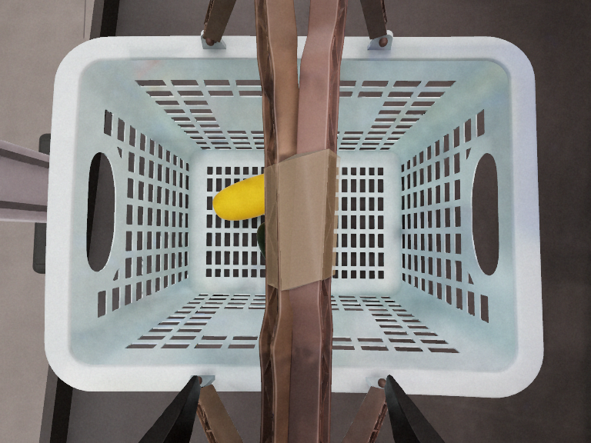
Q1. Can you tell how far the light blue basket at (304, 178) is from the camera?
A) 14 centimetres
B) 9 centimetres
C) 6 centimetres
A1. B

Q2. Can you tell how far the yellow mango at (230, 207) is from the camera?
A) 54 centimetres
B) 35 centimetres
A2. B

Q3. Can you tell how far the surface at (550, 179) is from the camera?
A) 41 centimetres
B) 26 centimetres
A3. A

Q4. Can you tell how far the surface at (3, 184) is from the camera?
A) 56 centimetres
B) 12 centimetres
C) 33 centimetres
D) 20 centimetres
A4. A

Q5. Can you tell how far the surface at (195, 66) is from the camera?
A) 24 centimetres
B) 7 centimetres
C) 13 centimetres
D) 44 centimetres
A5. A

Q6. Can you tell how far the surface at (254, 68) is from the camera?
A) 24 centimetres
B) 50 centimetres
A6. A

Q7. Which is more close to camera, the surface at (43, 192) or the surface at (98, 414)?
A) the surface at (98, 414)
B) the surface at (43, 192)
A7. A

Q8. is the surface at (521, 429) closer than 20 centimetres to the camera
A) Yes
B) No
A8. B

